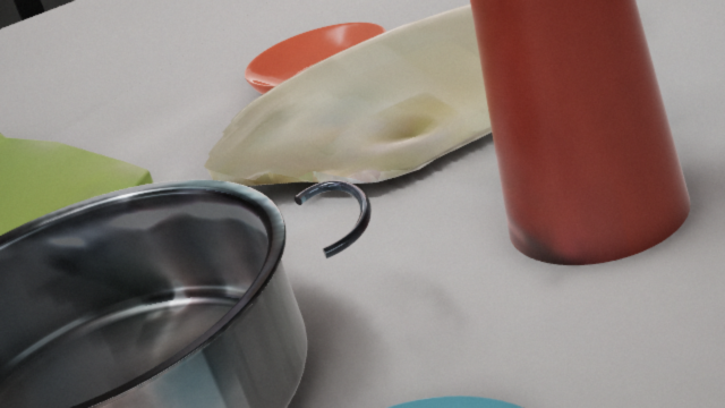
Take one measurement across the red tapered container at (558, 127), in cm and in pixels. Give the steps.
True size ~ 3.9 cm
Opposite edges: (492, 139), (666, 110)
Size in pixels = sqrt((666 - 492)**2 + (139 - 110)**2) = 176 px
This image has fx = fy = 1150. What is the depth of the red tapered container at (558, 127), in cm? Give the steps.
Distance from the camera = focal length * true size / size in pixels = 1150 * 3.9 / 176 = 25.5 cm
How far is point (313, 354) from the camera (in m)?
0.262
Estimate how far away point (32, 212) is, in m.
0.366
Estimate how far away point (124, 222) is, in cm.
29.1
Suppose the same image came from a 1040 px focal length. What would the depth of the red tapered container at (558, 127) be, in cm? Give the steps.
Distance from the camera = focal length * true size / size in pixels = 1040 * 3.9 / 176 = 23.0 cm
